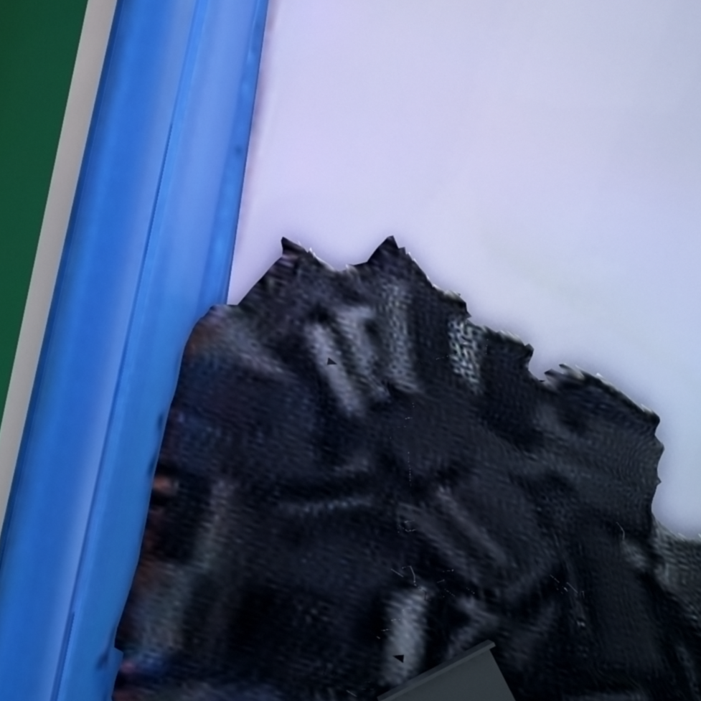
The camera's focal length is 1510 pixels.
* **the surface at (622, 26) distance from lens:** 329mm.
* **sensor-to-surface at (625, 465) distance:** 308mm.
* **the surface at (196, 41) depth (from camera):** 294mm.
